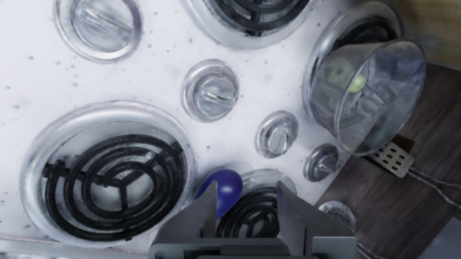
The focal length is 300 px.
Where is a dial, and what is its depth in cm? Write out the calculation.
Pixel: (103, 23)
Endpoints: (83, 40), (123, 0)
Size in the image = sqrt((123 - 83)^2 + (40 - 0)^2) = 57 px
Physical size: about 3.4 cm
Distance from the camera = focal length * physical size / size in the image = 300 * 3.4 / 57 = 17.9 cm
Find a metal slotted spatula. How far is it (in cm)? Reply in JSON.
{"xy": [405, 168], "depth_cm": 33.8}
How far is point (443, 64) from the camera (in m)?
0.358
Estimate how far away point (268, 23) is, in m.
0.227
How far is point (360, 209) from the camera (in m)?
0.371
